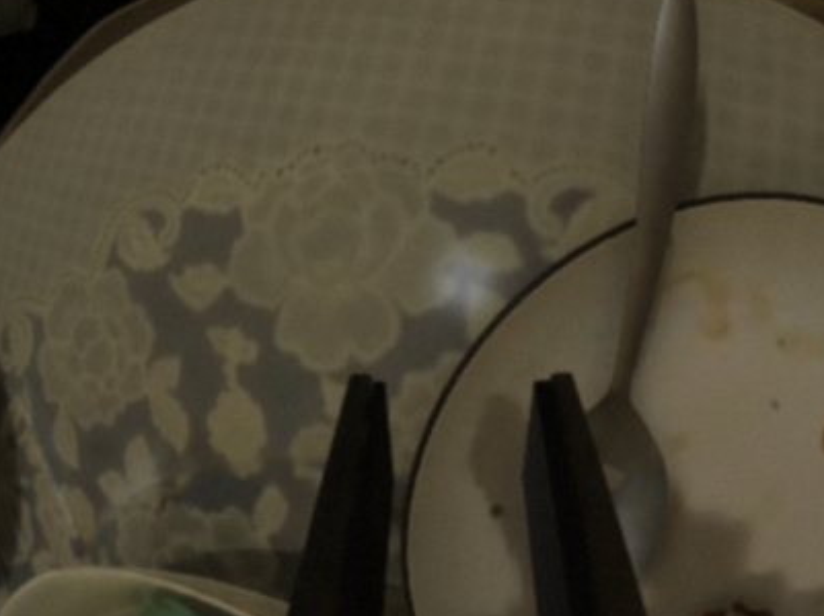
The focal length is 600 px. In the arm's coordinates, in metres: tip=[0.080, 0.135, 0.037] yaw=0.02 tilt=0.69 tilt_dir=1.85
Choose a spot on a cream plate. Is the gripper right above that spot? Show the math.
Cream plate: at (790, 376)
Going straight down, the gripper lands at: (501, 400)
Offset right in the picture ≈ 0.093 m
Offset up in the picture ≈ 0.003 m
Picture right, in the arm's axes = (cos(yaw), sin(yaw)) = (cos(0.02), sin(0.02)) = (1.000, 0.020)
Picture up, in the arm's axes = (-sin(yaw), cos(yaw)) = (-0.020, 1.000)
Move = offset right · picture right + offset up · picture up = 0.093 · (1.000, 0.020) + 0.003 · (-0.020, 1.000) = (0.093, 0.005) m
Goal = tip + move = (0.080, 0.135) + (0.093, 0.005) = (0.173, 0.140) m
Length of the move = √(0.093² + 0.005²) = 0.093 m
Lined up (within 0.02 m)? 0.093 ≥ 0.02, so no
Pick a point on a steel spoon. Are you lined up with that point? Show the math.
Steel spoon: at (640, 495)
Going straight down, the gripper lands at: (501, 400)
Offset right in the picture ≈ 0.043 m
Offset up in the picture ≈ -0.033 m
Picture right, in the arm's axes = (cos(yaw), sin(yaw)) = (cos(0.02), sin(0.02)) = (1.000, 0.020)
Picture up, in the arm's axes = (-sin(yaw), cos(yaw)) = (-0.020, 1.000)
Move = offset right · picture right + offset up · picture up = 0.043 · (1.000, 0.020) + (-0.033) · (-0.020, 1.000) = (0.044, -0.032) m
Goal = tip + move = (0.080, 0.135) + (0.044, -0.032) = (0.124, 0.103) m
Length of the move = √(0.044² + (-0.032)²) = 0.054 m
Lined up (within 0.02 m)? 0.054 ≥ 0.02, so no
